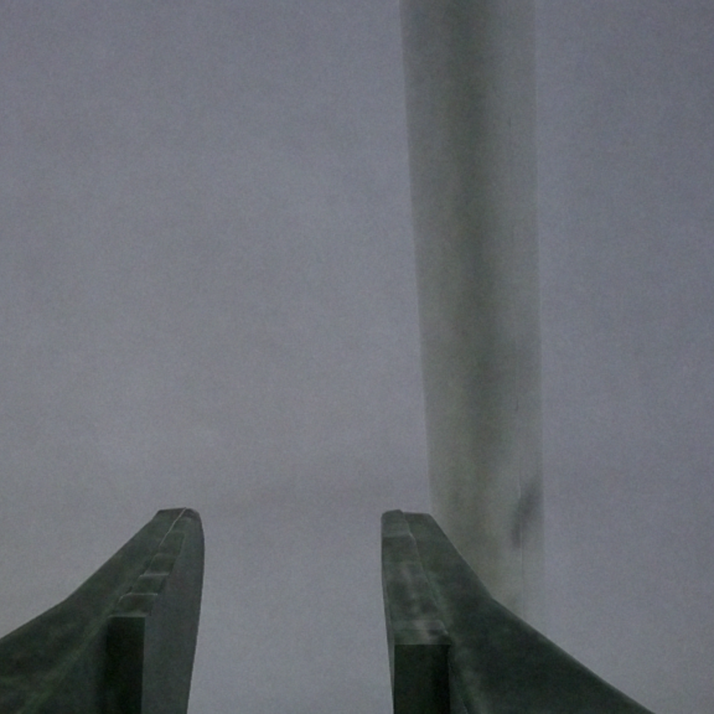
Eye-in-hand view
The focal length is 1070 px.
Q: In this image, how far are the gripper's fingertips from the spot at (367, 46)? Give it in centimeters. Reply in plain English.
A: Right now, the spot at (367, 46) is 38.2 cm from the gripper tips.
Q: In this image, how far are the gripper's fingertips from the spot at (144, 424)? Give it in centimeters. Reply in plain English.
A: Right now, the spot at (144, 424) is 42.9 cm from the gripper tips.
